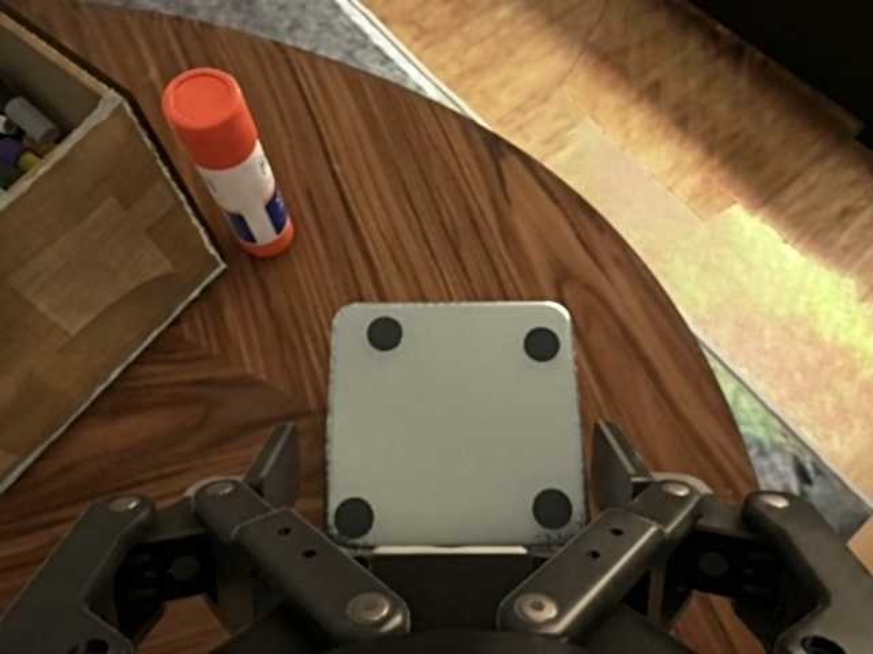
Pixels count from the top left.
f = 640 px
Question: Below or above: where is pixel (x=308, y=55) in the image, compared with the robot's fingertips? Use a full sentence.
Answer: In the image, pixel (x=308, y=55) is above the robot's fingertips.

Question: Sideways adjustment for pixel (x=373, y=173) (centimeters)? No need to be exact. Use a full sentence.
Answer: In the left-right direction, pixel (x=373, y=173) is displaced from the claw by 4 cm to the left.

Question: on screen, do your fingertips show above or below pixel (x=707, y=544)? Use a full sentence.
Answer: The fingertips appear above pixel (x=707, y=544) in the image.

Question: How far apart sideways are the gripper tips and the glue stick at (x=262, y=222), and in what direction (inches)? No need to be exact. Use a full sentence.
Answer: The side offset from the fingertips to the glue stick at (x=262, y=222) works out to 3 in to the left.

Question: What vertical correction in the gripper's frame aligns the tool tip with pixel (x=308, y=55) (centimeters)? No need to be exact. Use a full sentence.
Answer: The gripper's vertical error to pixel (x=308, y=55), expressed in its own frame, is 14 cm up.

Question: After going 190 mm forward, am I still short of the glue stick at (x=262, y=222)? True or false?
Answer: False.

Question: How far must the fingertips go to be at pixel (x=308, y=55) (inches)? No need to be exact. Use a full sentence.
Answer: Right now, pixel (x=308, y=55) is 10 in from the gripper tips.

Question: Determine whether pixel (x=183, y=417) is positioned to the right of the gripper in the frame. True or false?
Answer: False.

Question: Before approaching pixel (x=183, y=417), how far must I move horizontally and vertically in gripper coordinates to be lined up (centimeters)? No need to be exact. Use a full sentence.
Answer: The in-plane displacement from the gripper axis to pixel (x=183, y=417) amounts to 11 cm to the left and 3 cm down.

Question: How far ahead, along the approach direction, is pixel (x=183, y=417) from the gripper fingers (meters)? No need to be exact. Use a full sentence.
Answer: Pixel (x=183, y=417) lies ahead of the gripper tips, along the gripper axis, by 0.08 m.

